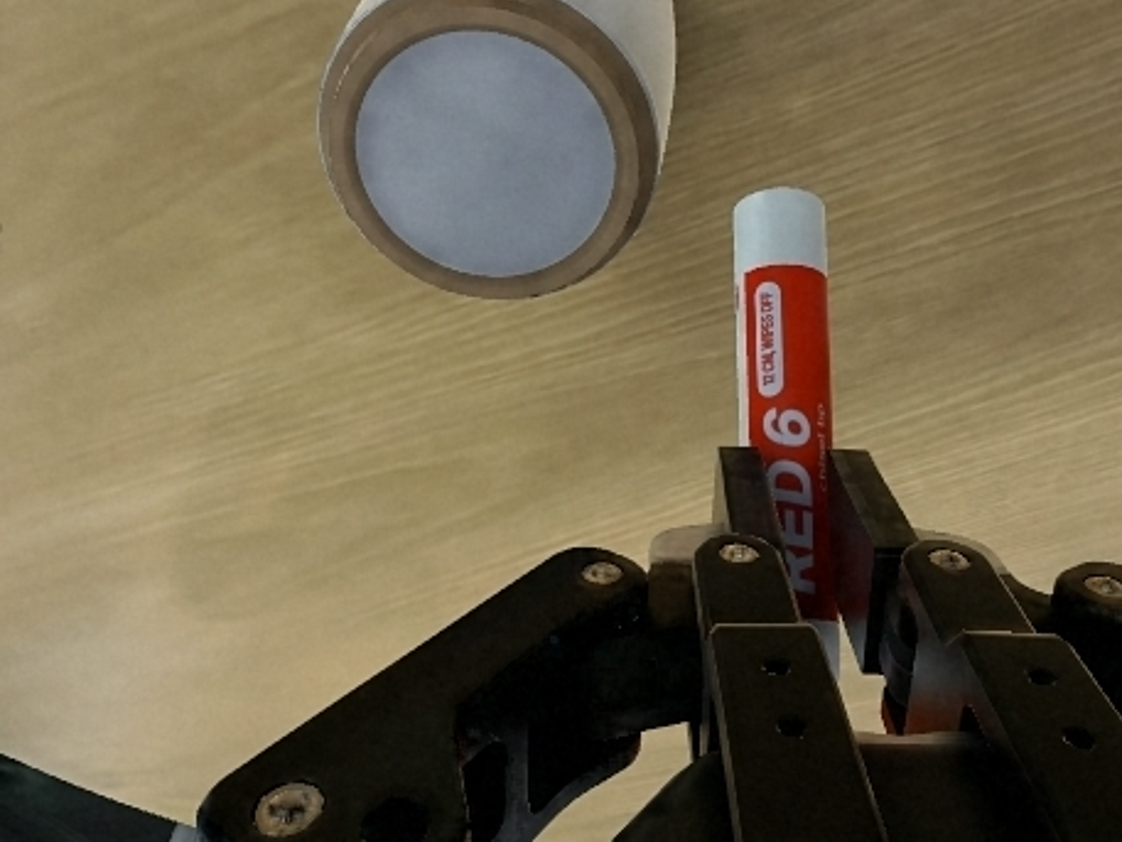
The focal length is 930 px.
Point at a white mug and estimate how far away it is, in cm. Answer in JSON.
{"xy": [536, 148], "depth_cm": 21.0}
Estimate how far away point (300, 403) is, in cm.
41.0
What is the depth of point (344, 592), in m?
0.481
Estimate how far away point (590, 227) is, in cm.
22.1
